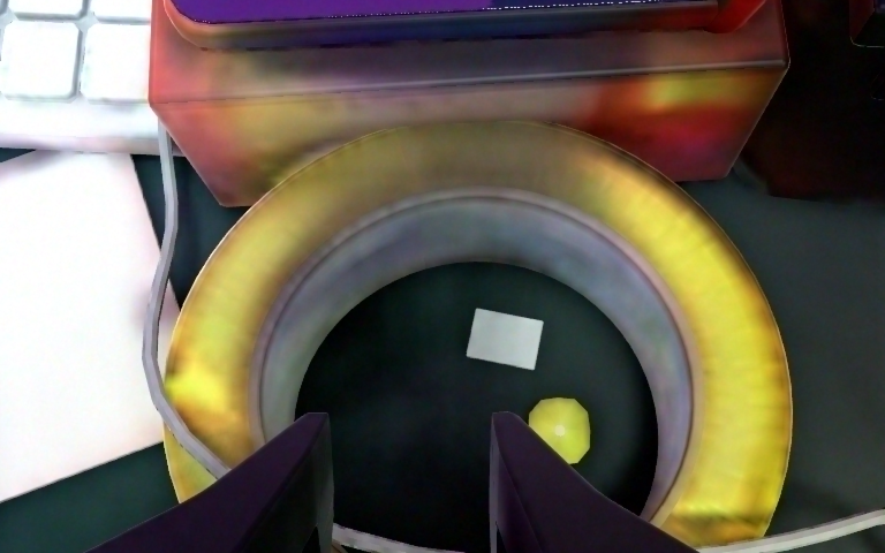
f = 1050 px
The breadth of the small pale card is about 0.015 meters.
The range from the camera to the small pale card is 0.226 meters.
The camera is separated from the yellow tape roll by 0.188 meters.
